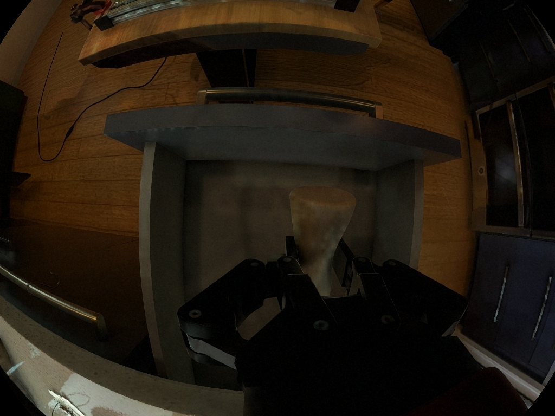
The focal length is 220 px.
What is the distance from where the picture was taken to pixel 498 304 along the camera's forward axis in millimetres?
714

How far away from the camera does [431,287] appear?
90mm

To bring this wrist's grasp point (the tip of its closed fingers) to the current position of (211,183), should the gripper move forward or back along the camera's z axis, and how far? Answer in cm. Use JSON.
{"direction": "forward", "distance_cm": 8.5}

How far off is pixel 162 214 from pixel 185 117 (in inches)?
4.05

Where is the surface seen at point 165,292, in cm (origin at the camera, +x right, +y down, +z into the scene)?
(-11.6, 8.7, 19.8)

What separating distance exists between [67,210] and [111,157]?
500 millimetres

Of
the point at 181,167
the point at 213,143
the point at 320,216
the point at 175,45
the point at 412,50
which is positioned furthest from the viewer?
the point at 412,50

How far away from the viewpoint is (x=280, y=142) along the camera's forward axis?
17.7 cm

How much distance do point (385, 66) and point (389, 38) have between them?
29.5 centimetres

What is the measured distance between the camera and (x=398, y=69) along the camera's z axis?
1051 mm

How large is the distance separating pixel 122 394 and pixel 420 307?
0.731ft

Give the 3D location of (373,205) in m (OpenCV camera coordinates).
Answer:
(0.123, -0.004, 0.265)

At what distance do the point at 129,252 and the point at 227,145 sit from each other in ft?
2.078

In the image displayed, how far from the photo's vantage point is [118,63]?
319 millimetres

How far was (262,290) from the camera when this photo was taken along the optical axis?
11.9 centimetres

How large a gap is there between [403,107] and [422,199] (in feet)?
3.922

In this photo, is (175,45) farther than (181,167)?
Yes

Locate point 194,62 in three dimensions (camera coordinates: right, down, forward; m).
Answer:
(-0.461, -0.815, 0.993)

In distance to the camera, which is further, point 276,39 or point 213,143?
point 276,39

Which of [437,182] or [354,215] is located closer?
[354,215]

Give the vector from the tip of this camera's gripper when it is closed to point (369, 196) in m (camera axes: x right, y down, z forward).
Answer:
(0.089, -0.046, 0.095)

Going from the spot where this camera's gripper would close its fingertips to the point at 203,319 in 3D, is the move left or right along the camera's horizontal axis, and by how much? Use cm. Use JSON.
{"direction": "left", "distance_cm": 5.5}

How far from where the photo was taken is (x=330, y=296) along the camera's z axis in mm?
263

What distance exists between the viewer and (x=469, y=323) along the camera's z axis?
0.931 m

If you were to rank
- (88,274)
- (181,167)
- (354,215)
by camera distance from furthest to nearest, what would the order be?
(88,274), (354,215), (181,167)

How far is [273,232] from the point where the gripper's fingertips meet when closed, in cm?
9.5

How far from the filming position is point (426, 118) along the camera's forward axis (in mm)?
1060
